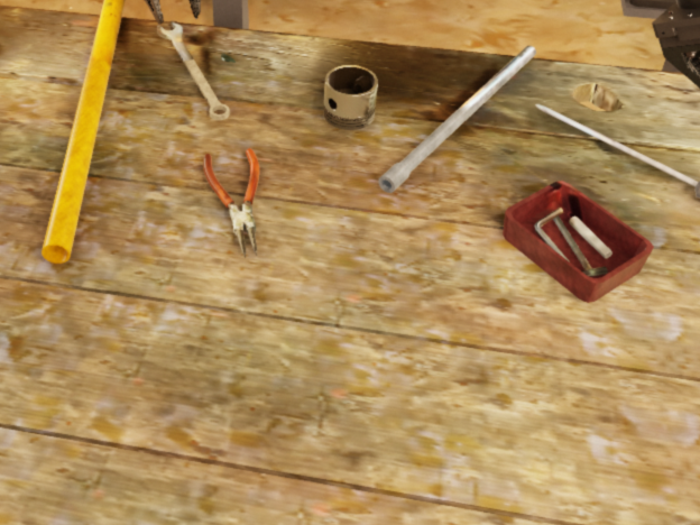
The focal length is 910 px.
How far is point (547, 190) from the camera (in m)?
0.853
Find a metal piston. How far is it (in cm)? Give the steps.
Position in the image: (357, 86)
Opposite edges: (348, 130), (352, 65)
Size in pixels = √((352 − 348)² + (130 − 65)²) = 65 px
Real size ≈ 7.1 cm
Distance from the camera = focal length × real size ÷ size in pixels = 910 × 7.1 ÷ 65 = 99.4 cm
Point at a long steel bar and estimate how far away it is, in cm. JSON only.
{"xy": [403, 169], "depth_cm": 89.3}
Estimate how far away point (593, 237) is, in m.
0.828
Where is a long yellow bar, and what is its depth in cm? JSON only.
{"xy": [101, 62], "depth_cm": 102.2}
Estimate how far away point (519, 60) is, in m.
1.033
